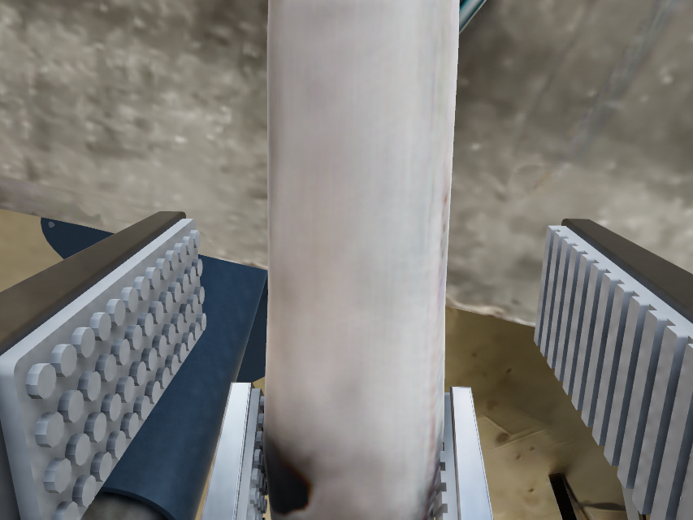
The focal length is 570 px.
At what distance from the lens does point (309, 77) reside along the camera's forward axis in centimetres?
8.6

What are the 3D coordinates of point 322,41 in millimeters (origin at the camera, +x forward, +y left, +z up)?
(84, 3, 32)

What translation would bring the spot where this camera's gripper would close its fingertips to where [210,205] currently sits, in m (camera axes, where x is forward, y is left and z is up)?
(0.087, 0.050, 0.021)

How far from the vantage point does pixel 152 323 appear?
79 mm

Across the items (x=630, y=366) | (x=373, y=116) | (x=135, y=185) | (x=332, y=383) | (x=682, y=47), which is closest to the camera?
(x=630, y=366)

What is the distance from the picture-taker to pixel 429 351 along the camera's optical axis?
108 millimetres

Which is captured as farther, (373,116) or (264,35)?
(264,35)

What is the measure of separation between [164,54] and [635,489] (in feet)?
0.526

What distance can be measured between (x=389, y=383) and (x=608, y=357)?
45mm

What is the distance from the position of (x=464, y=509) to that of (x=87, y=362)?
0.085 metres

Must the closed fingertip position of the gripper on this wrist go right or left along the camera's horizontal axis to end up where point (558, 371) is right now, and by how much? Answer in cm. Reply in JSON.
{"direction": "right", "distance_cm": 2.9}

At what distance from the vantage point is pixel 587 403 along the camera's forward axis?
7.8 centimetres

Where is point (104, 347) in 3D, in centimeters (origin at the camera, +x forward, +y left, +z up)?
(6.7, 2.8, -1.0)

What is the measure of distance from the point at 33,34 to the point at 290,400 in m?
0.134

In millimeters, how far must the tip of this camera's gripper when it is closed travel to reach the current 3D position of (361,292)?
7

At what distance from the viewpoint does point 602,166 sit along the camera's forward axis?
18.1 centimetres

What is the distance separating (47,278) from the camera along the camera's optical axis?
67mm

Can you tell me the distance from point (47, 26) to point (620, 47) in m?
0.164

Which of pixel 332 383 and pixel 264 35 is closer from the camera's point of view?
pixel 332 383

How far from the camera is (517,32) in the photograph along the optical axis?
16.2cm

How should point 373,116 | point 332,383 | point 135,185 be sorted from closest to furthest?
point 373,116, point 332,383, point 135,185

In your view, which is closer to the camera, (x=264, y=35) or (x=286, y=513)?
(x=286, y=513)

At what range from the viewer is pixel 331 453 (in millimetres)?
116

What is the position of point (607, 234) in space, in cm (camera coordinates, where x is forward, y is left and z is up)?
(8.9, -4.1, 0.4)

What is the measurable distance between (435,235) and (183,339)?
0.046m

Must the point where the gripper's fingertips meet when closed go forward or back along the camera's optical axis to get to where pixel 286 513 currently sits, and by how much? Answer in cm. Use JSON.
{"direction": "forward", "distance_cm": 2.2}

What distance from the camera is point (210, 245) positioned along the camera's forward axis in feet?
0.658
